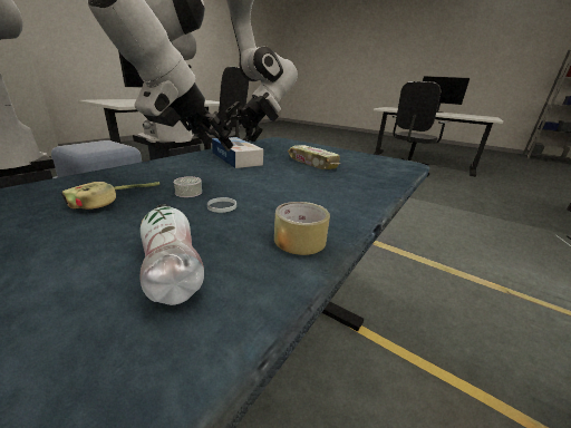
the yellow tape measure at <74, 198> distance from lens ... 51 centimetres
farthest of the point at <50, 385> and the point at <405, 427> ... The point at <405, 427>
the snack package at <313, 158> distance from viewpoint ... 89 centimetres
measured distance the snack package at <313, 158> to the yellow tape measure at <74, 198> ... 63 centimetres
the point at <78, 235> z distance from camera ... 45 centimetres
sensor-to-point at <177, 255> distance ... 30 centimetres
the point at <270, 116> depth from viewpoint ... 94 centimetres
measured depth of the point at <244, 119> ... 97 centimetres
